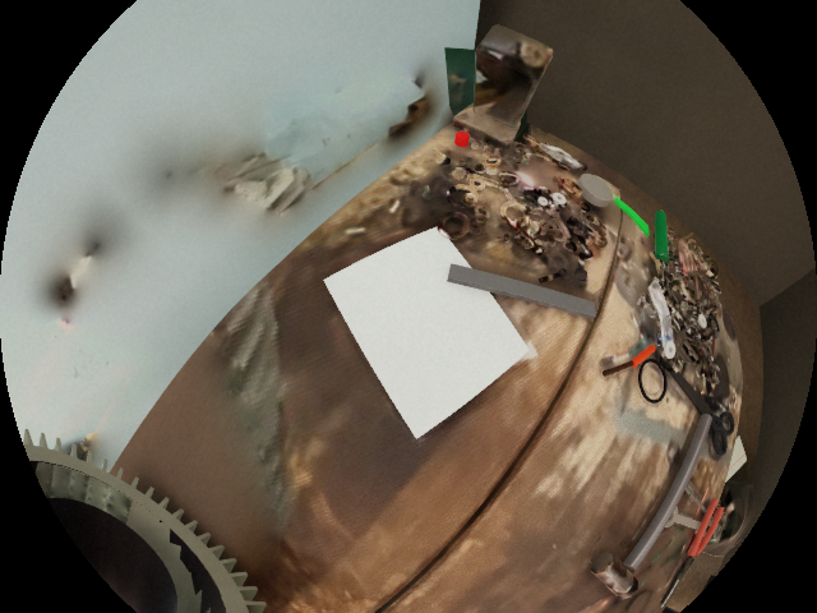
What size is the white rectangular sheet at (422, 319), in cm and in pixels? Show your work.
True size ≈ 18.2 cm
Edge pixels: (377, 251), (474, 397)
Apparent size = √((474 - 377)² + (397 - 251)²) = 175 px
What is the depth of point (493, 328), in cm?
27.8
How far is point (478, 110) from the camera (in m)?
0.41
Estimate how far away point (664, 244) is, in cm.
29.9
